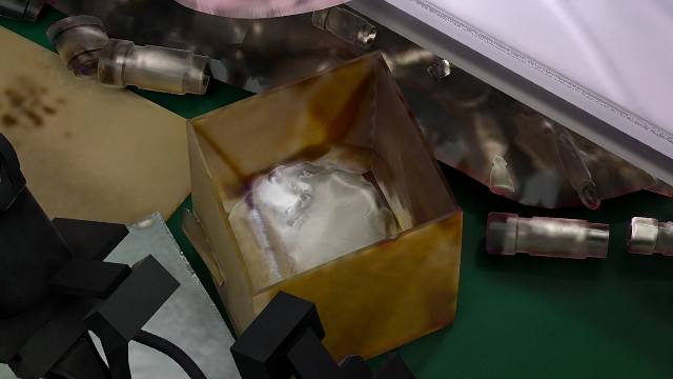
Prompt: Checking: how far is the pipe fitting near (188, 68) from the point at (379, 341)? I need it in m.
Response: The direct distance between the pipe fitting near (188, 68) and the point at (379, 341) works out to 0.277 m.

Prompt: What's the range from the camera to the pipe fitting near (188, 68)? I need it in m.
Response: In camera coordinates, the pipe fitting near (188, 68) has a depth of 1.255 m.

Prompt: How far away from the viewer does the point at (588, 154) sit? I need it in m.
Response: The estimated depth of the point at (588, 154) from the camera is 1.191 m.

Prompt: depth of the point at (379, 341)
I need it in m.
Response: From the lens, the point at (379, 341) is about 1.124 m away.

